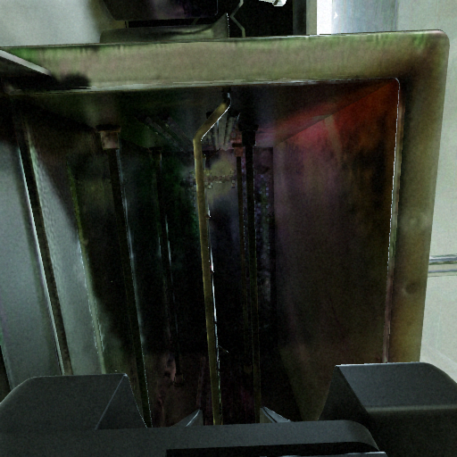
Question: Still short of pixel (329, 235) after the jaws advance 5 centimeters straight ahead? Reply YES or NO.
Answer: YES

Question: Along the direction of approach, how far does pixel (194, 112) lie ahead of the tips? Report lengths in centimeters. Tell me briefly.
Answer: Looks like 5.6 centimeters.

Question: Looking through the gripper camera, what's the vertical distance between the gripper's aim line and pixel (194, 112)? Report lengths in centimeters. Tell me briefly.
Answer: I'd say 15.7 centimeters up.

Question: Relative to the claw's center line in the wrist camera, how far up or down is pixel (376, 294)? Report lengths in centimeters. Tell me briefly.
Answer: Looks like 6.1 centimeters up.

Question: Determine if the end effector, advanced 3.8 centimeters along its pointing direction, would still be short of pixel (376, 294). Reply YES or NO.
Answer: NO

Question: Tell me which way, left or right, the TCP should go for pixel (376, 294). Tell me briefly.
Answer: The answer is right.

